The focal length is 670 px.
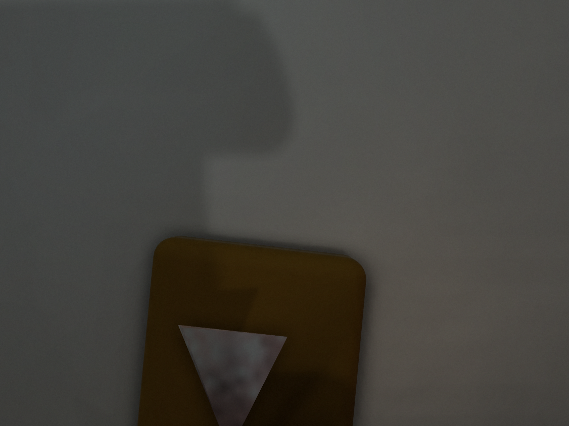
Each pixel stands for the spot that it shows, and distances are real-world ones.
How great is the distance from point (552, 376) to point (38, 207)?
10.9cm

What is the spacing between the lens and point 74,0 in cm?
13.6

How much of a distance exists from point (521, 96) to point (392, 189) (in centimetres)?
3.2

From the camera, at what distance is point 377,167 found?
13.5cm

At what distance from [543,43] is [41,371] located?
0.395ft

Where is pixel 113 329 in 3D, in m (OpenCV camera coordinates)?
(-0.034, 0.024, 0.135)

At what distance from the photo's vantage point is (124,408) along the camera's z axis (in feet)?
0.444

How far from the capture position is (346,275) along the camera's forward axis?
0.123 m

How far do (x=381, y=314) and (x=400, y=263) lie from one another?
0.011 m

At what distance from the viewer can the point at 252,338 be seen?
0.099 meters

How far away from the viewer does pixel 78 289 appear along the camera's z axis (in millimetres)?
135

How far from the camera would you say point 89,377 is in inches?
5.33

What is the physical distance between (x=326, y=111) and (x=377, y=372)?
0.053 meters

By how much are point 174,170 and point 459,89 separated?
5.9 centimetres

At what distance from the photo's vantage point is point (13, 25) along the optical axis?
0.136 metres

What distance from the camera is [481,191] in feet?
0.444

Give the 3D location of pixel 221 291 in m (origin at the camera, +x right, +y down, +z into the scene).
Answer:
(-0.012, 0.014, 0.124)

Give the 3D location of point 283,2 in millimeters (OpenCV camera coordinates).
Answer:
(0, -42, 136)
